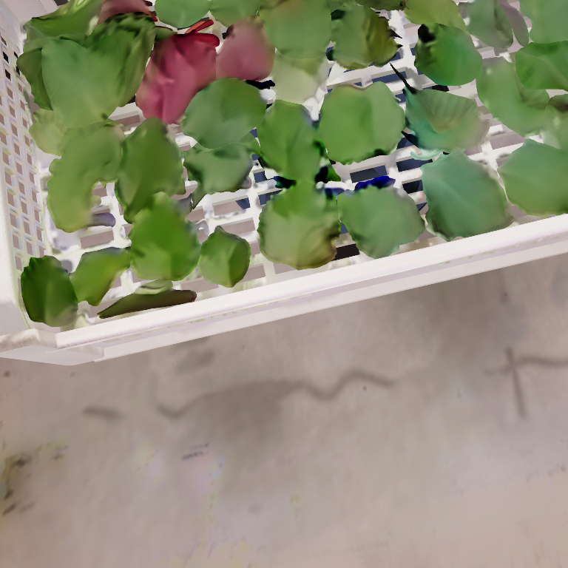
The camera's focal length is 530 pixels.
How far is it from the spot at pixel (79, 360) over to the leaf seen at (367, 214)? Roughly is fine. Answer in a sentence.

Measured point to point, the spot at pixel (79, 360) and the leaf seen at (367, 214) are 29 centimetres apart.

How far does the leaf seen at (367, 214) lie from the point of view of this shot? Roughly is fine. Answer in a sentence.

The camera sees the leaf seen at (367, 214) at a depth of 46 centimetres.

What is the distance between the camera and the spot at pixel (83, 117)? Roughly is fine. Answer in a sentence.

The range from the camera to the spot at pixel (83, 117) is 49 centimetres.

Along the viewing direction, how far away is the spot at pixel (296, 38)? Roughly is fine. Answer in a sentence.

From the viewpoint of this photo, the spot at pixel (296, 38) is 50 centimetres away.

At what distance from the camera does the spot at pixel (39, 118) appear? Roughly is fine. Answer in a sentence.

Measured from the camera, the spot at pixel (39, 118) is 51 centimetres away.

